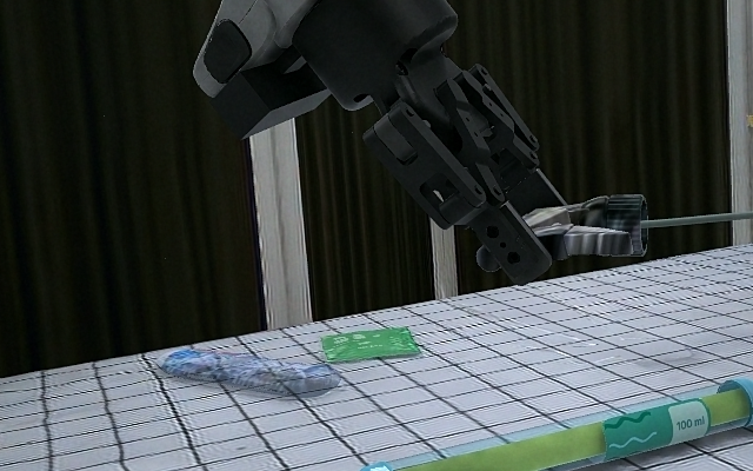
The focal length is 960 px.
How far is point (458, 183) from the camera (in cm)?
43.3
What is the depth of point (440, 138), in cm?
46.6
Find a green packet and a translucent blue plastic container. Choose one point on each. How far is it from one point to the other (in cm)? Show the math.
Green packet: pixel (355, 351), depth ≈ 88.4 cm
Translucent blue plastic container: pixel (265, 378), depth ≈ 79.0 cm
Difference across the image ≈ 7.4 cm
Depth difference = 88.4 − 79.0 = 9.4 cm
Distance = √(difference across the image² + depth difference²) = √(7.4² + 9.4²) = 12.0 cm
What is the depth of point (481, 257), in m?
0.474
